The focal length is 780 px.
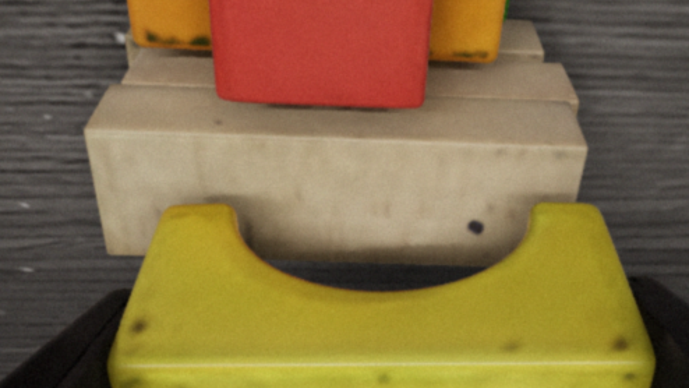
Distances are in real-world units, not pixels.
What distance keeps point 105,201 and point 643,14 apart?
0.105 m

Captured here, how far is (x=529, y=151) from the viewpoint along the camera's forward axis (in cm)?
11.4

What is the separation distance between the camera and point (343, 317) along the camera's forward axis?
86 mm

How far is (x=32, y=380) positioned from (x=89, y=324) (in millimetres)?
13

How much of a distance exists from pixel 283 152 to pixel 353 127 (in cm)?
1.1

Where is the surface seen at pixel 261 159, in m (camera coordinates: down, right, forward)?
(-0.005, -0.012, 0.117)

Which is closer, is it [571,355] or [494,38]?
[571,355]

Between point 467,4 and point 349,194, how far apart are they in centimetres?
3.4

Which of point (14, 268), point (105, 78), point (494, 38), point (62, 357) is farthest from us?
point (14, 268)

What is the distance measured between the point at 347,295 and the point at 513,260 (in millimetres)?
21

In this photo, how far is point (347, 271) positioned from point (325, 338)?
10.4cm

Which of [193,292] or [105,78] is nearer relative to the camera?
[193,292]

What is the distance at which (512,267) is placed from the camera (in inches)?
3.62

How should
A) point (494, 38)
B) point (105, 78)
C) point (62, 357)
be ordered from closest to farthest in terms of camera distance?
point (62, 357) → point (494, 38) → point (105, 78)

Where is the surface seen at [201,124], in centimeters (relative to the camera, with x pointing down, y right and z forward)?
(-1.0, -2.1, 11.7)

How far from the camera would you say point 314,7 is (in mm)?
102

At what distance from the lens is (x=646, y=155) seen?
16.6cm

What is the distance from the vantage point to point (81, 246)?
0.611 feet

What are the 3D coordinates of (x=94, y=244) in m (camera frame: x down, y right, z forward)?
(0.012, -0.059, 0.186)

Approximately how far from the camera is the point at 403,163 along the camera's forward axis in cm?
11.7

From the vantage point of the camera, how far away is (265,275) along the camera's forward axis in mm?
92

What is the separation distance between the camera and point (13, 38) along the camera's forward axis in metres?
0.156

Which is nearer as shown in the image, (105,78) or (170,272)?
(170,272)
